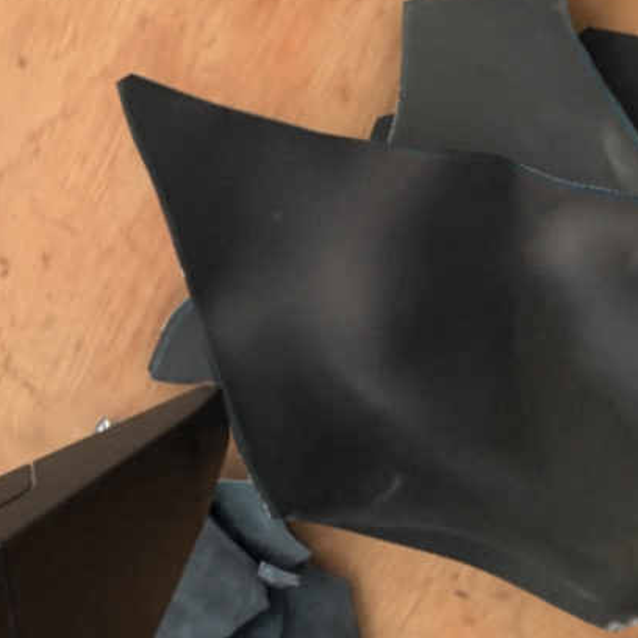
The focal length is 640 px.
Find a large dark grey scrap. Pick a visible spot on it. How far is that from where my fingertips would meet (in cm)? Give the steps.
Where the fingertips would meet: pixel (460, 419), depth ≈ 10.8 cm
Large dark grey scrap: pixel (540, 416), depth ≈ 11.2 cm
Ahead = object depth - fingertip depth = 11.2 - 10.8 = 0.4 cm
Right of the fingertips ≈ 1.4 cm
Down from the fingertips ≈ 0.1 cm
Straight-line distance = √(ahead² + right² + down²) = √(0.4² + 1.4² + 0.1²) = 1.5 cm
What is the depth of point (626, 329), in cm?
10.1
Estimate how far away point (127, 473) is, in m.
0.075
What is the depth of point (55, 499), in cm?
6.4
